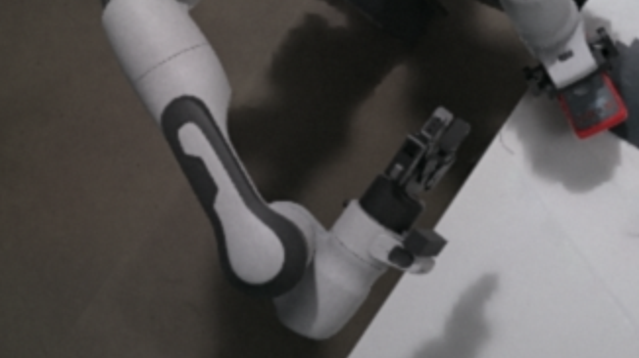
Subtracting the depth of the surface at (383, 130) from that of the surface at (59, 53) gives 0.4 m.
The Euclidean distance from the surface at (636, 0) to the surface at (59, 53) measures 1.9 m.
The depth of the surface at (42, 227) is 2.7 m.
